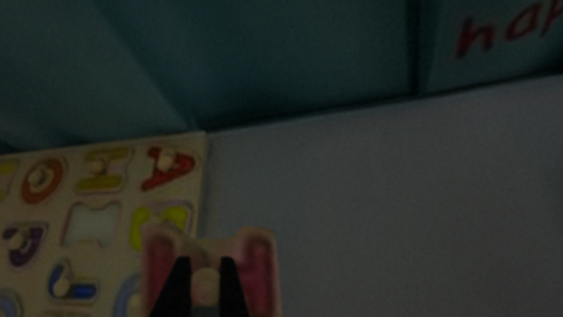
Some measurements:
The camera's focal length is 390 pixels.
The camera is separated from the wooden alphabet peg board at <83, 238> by 24 cm.
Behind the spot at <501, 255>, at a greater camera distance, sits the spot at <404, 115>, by 4 cm.
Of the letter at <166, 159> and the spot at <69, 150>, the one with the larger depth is the spot at <69, 150>.
